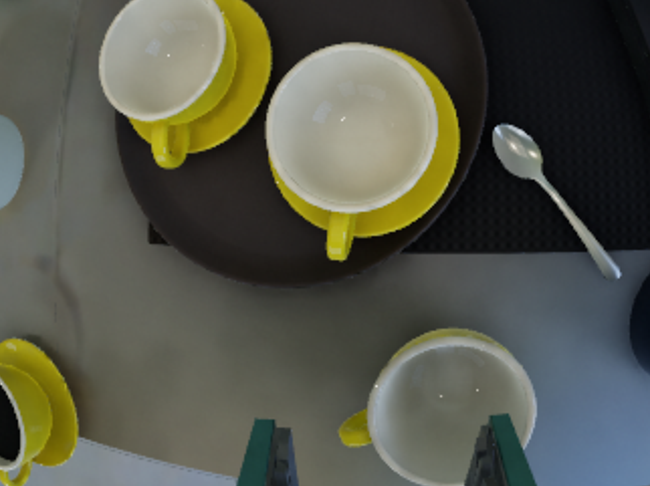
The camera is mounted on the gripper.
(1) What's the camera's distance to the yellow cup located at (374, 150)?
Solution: Around 30.9 centimetres.
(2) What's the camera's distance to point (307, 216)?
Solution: Around 31.7 centimetres.
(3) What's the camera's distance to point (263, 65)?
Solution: Around 32.3 centimetres.
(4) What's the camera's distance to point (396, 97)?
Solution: Around 29.3 centimetres.
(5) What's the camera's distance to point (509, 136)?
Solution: Around 30.5 centimetres.
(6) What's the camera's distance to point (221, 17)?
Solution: Around 27.8 centimetres.
